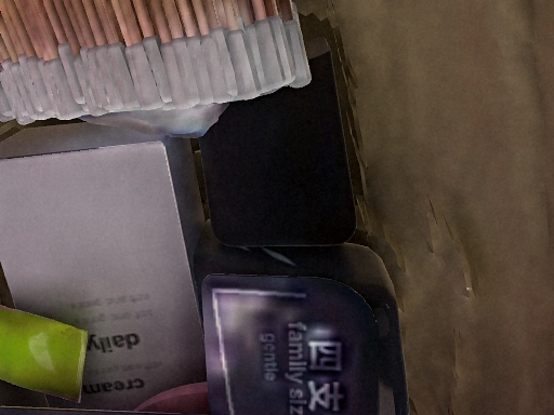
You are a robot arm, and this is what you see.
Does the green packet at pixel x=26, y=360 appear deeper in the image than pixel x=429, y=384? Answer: no
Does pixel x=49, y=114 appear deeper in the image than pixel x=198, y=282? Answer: no
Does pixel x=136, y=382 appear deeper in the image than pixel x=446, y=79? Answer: yes
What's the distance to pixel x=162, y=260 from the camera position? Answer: 137mm
